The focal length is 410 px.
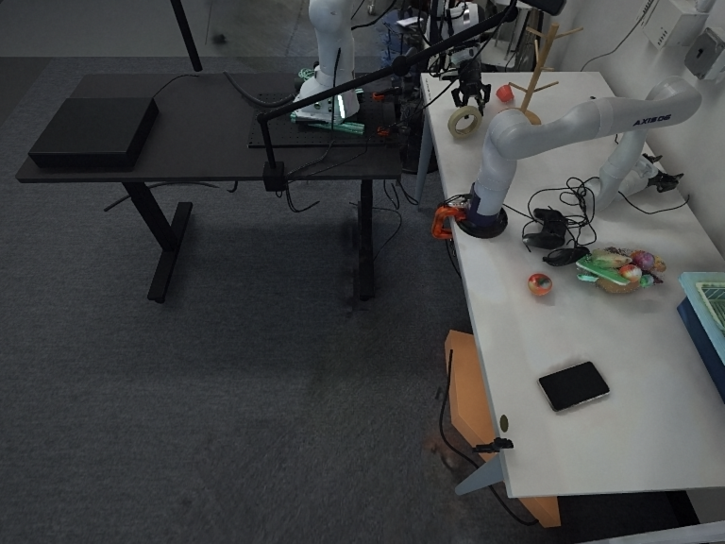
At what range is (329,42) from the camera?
1163 millimetres

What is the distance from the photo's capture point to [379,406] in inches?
64.99

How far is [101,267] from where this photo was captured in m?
2.014

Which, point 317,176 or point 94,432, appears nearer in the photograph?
point 317,176

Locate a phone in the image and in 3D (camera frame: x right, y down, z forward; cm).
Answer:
(572,391), at (48.5, 27.6, 93.9)

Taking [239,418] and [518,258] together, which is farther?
[239,418]

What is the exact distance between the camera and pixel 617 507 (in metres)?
1.461

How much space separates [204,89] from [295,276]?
89.1cm

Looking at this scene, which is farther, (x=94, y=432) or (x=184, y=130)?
(x=94, y=432)

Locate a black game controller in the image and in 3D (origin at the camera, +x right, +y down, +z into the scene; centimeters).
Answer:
[547,241], at (52.1, -8.7, 114.7)

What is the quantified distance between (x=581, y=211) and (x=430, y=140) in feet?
2.619

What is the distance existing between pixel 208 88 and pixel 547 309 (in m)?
1.417

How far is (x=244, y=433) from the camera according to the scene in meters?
1.586

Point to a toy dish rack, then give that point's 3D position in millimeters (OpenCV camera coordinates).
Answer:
[700, 285], at (826, 33, 992)

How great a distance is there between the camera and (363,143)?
52.70 inches

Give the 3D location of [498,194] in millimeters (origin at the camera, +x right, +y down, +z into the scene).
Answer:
(370, -211, 1102)

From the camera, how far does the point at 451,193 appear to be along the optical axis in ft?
4.294

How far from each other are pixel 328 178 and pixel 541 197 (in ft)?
2.234

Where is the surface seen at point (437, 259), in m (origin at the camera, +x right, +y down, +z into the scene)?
(0.382, -0.065, 2.070)

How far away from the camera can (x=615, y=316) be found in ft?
3.487

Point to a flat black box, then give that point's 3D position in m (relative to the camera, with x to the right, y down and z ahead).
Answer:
(109, 135), at (-0.799, -0.430, 1.281)
